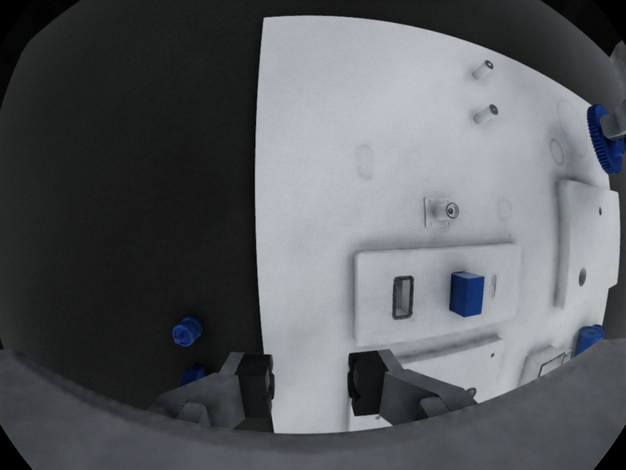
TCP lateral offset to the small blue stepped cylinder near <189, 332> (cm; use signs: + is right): -6.6
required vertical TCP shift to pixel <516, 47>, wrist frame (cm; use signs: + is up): +23.3
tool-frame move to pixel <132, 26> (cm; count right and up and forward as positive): [-15.9, +23.3, +5.6]
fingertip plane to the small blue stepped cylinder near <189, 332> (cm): 3.8
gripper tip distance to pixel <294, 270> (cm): 5.7
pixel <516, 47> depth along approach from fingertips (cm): 6.0
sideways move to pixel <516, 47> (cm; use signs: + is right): +20.4
